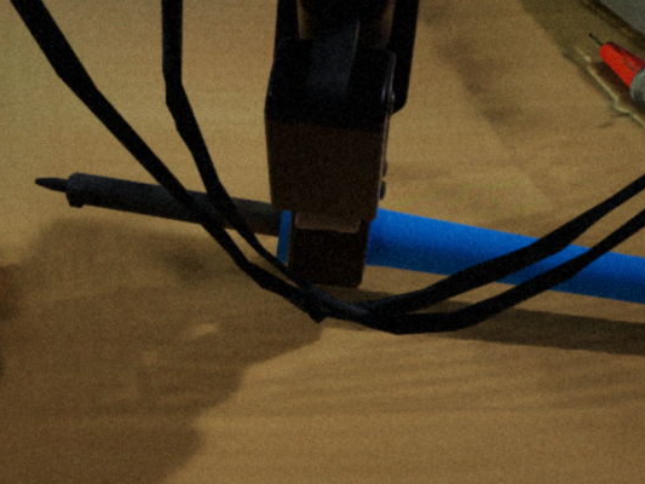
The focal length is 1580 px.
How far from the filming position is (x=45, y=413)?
0.420 metres

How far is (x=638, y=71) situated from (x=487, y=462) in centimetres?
19.1

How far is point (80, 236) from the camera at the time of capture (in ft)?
1.568

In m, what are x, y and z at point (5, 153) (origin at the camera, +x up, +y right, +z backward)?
(0.029, -0.102, -0.508)

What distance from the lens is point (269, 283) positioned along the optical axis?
332 mm

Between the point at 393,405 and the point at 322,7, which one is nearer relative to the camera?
the point at 322,7

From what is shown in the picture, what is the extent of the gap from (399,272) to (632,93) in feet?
0.427

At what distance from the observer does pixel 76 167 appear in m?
0.505

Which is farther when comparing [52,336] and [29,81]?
[29,81]

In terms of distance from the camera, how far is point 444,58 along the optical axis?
569mm

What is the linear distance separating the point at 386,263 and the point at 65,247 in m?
0.098

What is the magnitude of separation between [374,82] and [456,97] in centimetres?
20.3

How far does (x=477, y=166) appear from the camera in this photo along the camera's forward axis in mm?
519

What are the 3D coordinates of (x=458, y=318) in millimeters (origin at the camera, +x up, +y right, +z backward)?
(-16, 29, -337)

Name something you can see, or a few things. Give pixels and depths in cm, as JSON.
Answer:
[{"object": "grey red test probe", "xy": [639, 75], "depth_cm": 54.8}]

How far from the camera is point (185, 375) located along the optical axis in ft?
1.425

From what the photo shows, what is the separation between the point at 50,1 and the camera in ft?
1.909

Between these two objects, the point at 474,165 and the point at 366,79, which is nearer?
the point at 366,79
